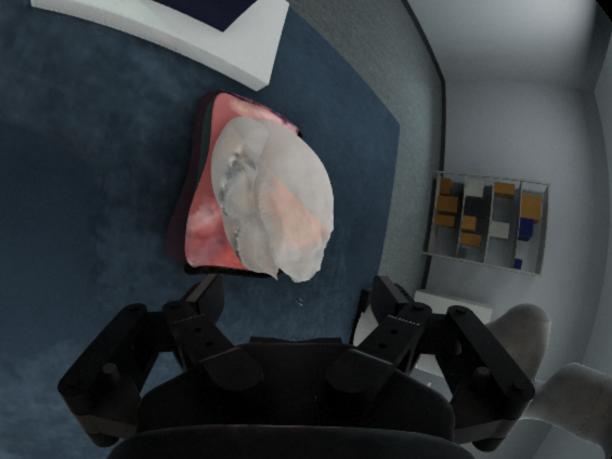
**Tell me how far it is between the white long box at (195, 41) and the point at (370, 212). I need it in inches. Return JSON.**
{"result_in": 16.6}

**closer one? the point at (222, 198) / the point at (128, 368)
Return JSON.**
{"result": "point at (128, 368)"}

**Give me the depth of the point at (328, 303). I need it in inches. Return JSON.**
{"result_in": 17.2}

